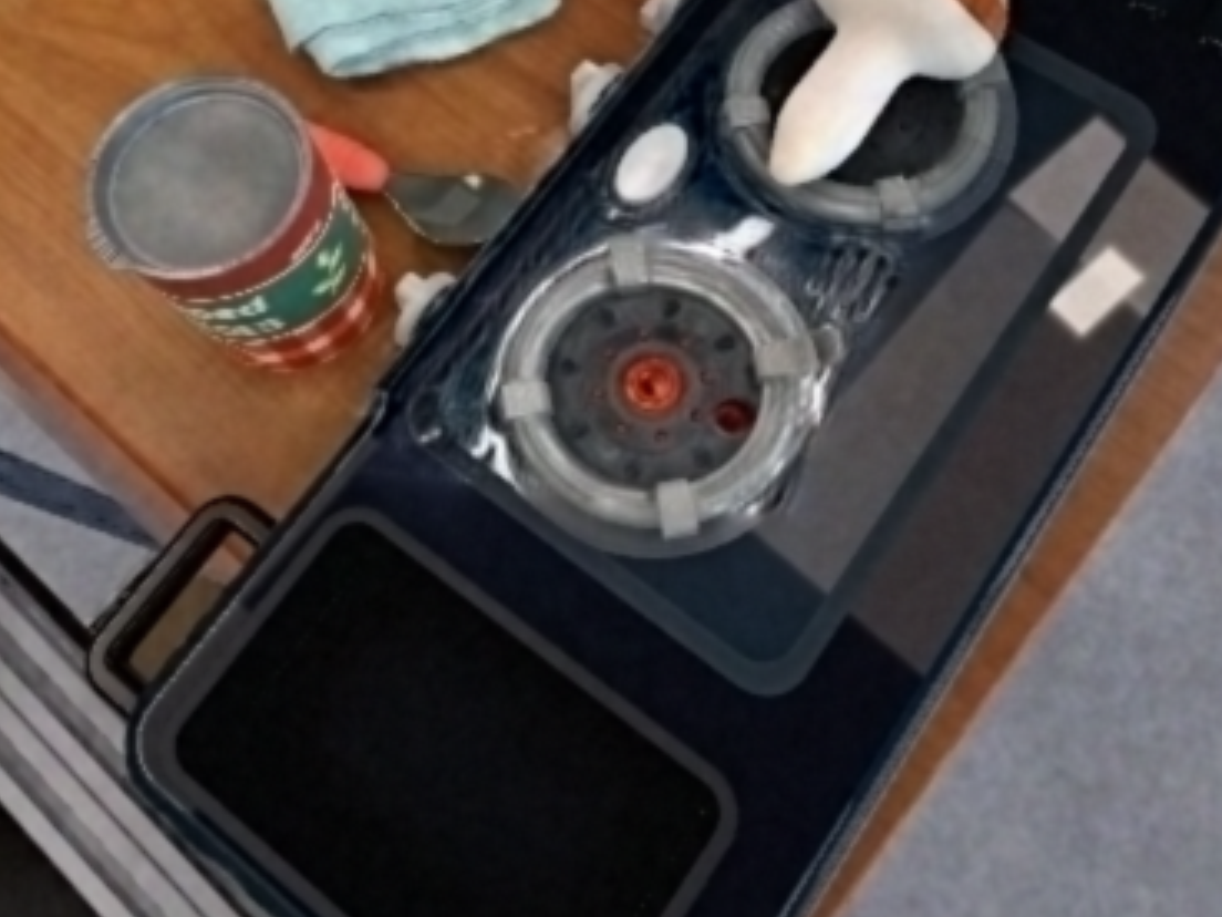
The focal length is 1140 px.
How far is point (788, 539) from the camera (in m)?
0.31
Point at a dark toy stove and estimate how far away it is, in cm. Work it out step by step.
Location: (390, 745)
Endpoints: (496, 229), (1029, 553)
Apparent size = sqrt((1029 - 496)^2 + (553 - 229)^2) = 624 px
Real size: about 17.3 cm
Distance = focal length * real size / apparent size = 1140 * 17.3 / 624 = 31.6 cm
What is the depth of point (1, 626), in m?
0.36
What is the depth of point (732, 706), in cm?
29.0
